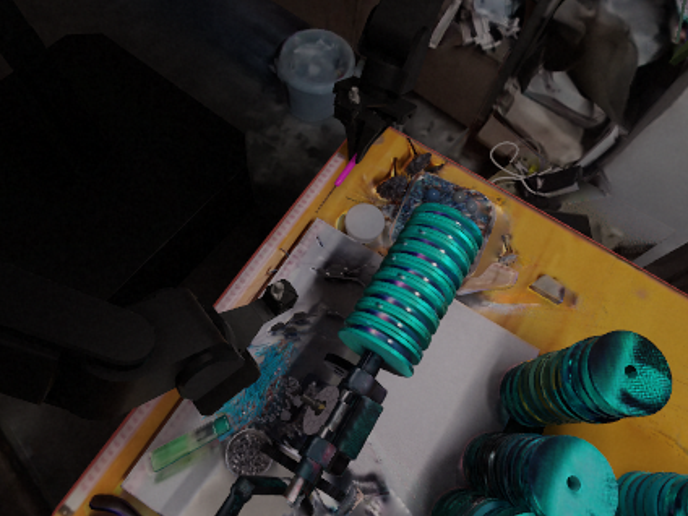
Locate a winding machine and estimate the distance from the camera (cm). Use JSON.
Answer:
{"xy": [380, 335], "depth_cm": 40.6}

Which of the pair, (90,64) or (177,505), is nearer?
(177,505)

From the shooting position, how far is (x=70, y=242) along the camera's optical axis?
1056mm

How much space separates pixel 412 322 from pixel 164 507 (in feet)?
1.12

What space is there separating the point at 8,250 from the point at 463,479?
1005 mm

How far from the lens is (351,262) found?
638 millimetres

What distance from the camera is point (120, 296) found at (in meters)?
1.05

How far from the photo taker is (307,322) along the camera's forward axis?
0.60m

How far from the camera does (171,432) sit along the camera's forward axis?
548 millimetres

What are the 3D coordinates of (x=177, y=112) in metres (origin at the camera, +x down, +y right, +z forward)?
(-0.353, -0.404, 1.199)

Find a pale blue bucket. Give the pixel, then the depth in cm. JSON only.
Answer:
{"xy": [323, 64], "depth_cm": 144.1}

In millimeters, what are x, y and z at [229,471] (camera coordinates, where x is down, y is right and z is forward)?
(233, -125, 537)

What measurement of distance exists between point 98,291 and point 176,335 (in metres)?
0.76

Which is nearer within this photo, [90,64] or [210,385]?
[210,385]

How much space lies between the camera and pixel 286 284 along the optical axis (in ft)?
1.61

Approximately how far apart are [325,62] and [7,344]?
1314mm

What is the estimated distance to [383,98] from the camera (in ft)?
2.05

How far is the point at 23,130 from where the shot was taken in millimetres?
928

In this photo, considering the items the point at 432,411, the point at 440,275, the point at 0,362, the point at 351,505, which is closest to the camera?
the point at 0,362
